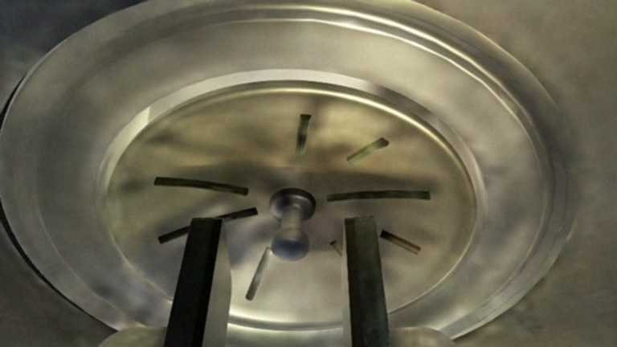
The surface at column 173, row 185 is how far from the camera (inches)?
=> Its depth is about 5.2 inches.
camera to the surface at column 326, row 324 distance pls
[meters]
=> 0.167 meters, roughly.
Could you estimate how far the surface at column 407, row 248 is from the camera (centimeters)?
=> That's 14.8 centimeters.
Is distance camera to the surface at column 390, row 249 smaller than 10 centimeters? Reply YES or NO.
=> NO
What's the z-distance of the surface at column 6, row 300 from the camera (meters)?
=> I'd estimate 0.155 meters.
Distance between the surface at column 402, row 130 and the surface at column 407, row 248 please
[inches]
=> Straight line: 1.6 inches.
